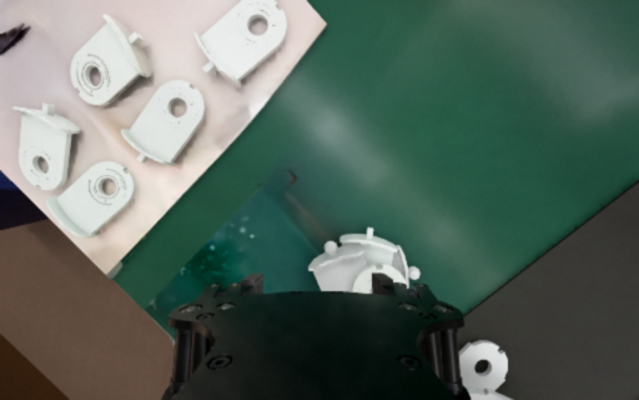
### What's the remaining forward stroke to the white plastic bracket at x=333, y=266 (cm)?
7.7 centimetres

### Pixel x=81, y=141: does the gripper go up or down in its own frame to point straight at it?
Up

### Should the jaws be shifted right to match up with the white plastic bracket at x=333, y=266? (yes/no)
Yes

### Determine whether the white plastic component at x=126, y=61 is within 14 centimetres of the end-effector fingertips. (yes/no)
No

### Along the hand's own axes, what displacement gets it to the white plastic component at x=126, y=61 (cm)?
Left by 19.3 centimetres / up by 20.4 centimetres / forward by 4.8 centimetres

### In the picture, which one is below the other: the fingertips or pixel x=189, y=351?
Pixel x=189, y=351

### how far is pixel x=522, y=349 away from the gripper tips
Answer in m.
0.267 metres

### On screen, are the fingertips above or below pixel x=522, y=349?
Above

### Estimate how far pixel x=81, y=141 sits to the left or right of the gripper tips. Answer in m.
Left by 0.267 metres

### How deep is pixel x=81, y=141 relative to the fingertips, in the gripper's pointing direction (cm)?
8.2 centimetres

